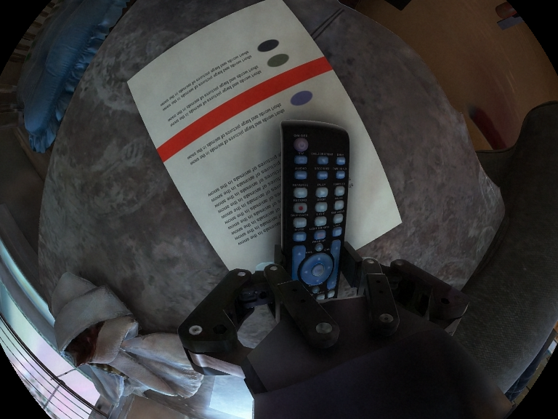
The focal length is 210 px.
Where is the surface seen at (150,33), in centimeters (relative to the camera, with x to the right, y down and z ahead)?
(-12.0, -16.3, 12.3)

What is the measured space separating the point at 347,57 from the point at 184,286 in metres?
0.251

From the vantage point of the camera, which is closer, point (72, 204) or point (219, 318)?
point (219, 318)

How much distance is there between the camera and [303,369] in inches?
2.17

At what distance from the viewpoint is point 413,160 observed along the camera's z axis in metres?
0.161

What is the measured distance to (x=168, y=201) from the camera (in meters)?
0.161

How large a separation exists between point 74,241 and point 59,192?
0.060 metres

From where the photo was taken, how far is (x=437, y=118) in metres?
0.152

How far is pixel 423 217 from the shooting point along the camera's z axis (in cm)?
17.4

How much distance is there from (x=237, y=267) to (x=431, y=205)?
19.1 cm

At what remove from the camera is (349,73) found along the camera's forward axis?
5.62 inches

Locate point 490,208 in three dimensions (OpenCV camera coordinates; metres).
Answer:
(0.270, -0.001, 0.177)

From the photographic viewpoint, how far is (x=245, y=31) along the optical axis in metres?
0.127

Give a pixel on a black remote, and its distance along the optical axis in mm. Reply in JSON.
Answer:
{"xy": [315, 161], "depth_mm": 129}

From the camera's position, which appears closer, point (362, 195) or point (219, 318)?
point (219, 318)

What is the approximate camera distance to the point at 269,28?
12.8 cm

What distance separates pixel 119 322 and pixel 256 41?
277 mm

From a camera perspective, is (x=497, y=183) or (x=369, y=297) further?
(x=497, y=183)
